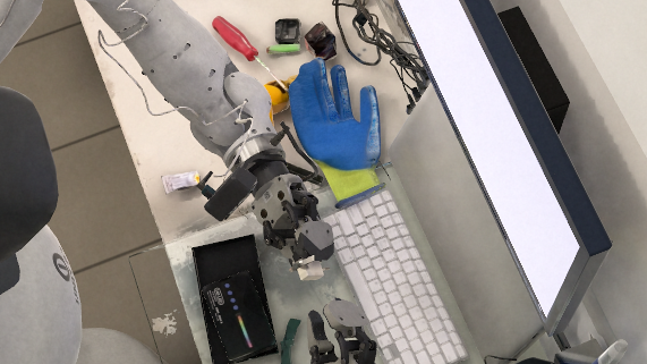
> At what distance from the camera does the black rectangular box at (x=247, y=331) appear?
1.61 m
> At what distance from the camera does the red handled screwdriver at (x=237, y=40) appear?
1.81 m
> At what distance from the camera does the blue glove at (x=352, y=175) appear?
1.71 m
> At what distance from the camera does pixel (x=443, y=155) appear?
1.58 m
